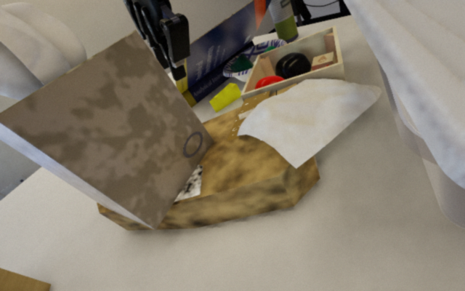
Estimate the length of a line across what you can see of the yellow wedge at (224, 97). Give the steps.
True size: about 6.3 cm
Endpoints: (212, 105), (238, 88)
Apparent size = sqrt((238 - 212)^2 + (105 - 88)^2) = 31 px
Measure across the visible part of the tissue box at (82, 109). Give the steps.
True size: about 13.3 cm
Endpoints: (45, 168), (134, 29)
Apparent size = sqrt((134 - 45)^2 + (168 - 29)^2) = 165 px
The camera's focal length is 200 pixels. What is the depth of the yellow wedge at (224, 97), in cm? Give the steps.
Distance = focal length * true size / apparent size = 200 * 6.3 / 31 = 40.6 cm
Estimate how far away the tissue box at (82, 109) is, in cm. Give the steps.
Distance = focal length * true size / apparent size = 200 * 13.3 / 165 = 16.1 cm
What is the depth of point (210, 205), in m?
0.196
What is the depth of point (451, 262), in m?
0.126
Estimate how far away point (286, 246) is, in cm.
17.7
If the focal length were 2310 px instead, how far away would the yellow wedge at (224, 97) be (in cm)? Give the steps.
Distance = focal length * true size / apparent size = 2310 * 6.3 / 31 = 469.5 cm
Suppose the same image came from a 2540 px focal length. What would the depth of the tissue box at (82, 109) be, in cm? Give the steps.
Distance = focal length * true size / apparent size = 2540 * 13.3 / 165 = 204.7 cm
